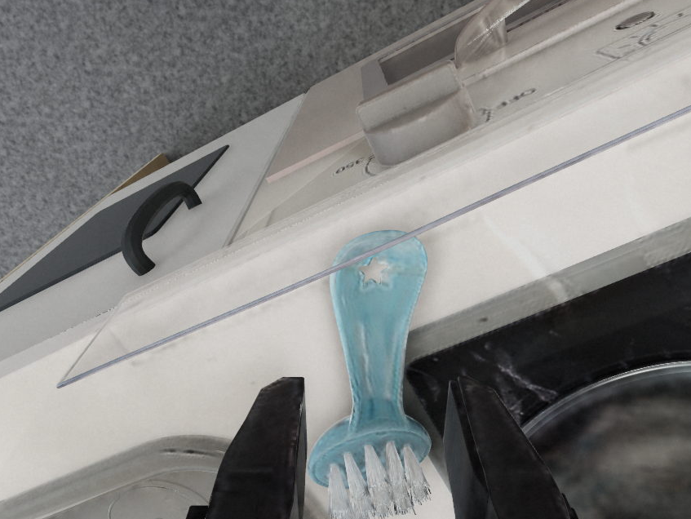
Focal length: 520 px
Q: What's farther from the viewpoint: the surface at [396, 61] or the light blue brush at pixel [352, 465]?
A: the surface at [396, 61]
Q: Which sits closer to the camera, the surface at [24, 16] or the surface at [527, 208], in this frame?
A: the surface at [527, 208]
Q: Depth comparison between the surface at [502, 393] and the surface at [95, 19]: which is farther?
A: the surface at [95, 19]
